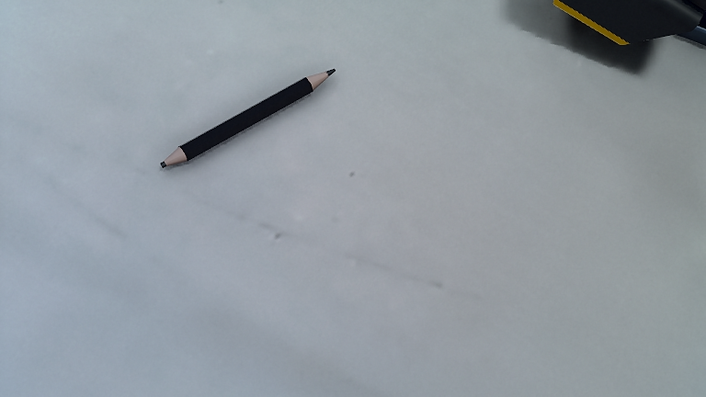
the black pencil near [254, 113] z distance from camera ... 20.5 inches
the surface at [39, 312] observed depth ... 19.1 inches
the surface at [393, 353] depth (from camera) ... 19.3 inches
